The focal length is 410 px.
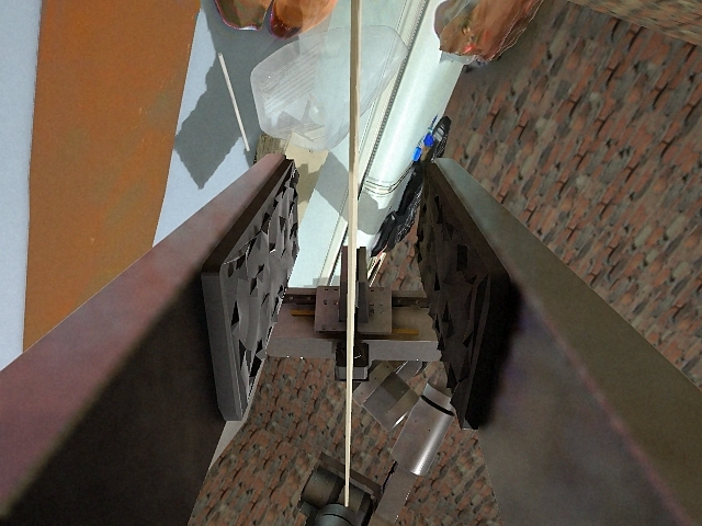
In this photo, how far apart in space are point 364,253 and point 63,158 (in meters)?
0.231

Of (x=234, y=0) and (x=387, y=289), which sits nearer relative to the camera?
(x=387, y=289)

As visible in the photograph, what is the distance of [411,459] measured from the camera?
2.425 feet

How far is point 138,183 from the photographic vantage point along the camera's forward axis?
38.2 centimetres

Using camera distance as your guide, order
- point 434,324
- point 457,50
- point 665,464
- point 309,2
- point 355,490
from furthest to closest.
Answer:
point 355,490 → point 457,50 → point 309,2 → point 434,324 → point 665,464

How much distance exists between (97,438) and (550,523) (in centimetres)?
3.3

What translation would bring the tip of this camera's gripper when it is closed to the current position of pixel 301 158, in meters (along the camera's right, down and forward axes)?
(-0.080, -0.152, 0.557)

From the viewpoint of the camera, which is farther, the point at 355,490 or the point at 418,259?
the point at 355,490

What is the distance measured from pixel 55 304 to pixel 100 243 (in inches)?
2.42

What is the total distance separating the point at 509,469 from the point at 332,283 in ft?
2.993

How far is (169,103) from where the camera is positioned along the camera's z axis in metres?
0.374

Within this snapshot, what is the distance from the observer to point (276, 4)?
446 millimetres

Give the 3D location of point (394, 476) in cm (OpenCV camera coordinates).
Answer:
(7.9, 38.7, 75.3)

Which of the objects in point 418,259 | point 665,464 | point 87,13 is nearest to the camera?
point 665,464

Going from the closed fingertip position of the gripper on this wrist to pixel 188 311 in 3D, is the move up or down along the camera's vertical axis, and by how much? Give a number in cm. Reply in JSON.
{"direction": "down", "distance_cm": 1.7}

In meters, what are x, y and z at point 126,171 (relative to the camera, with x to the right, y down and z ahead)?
(-0.196, -0.080, 0.362)

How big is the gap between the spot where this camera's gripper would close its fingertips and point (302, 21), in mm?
489

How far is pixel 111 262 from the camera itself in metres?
0.394

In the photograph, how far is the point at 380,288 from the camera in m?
0.335

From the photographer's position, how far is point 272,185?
0.069 meters

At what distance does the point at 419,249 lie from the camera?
9.2 cm

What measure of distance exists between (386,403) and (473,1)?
585 mm

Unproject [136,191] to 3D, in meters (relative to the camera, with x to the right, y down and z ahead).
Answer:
(-0.199, -0.067, 0.384)

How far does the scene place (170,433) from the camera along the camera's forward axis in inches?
1.45

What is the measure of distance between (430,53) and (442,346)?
2.344 feet

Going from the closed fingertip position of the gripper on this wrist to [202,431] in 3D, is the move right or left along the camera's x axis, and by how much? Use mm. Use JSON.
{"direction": "left", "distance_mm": 18}

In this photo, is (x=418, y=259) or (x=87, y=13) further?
(x=87, y=13)
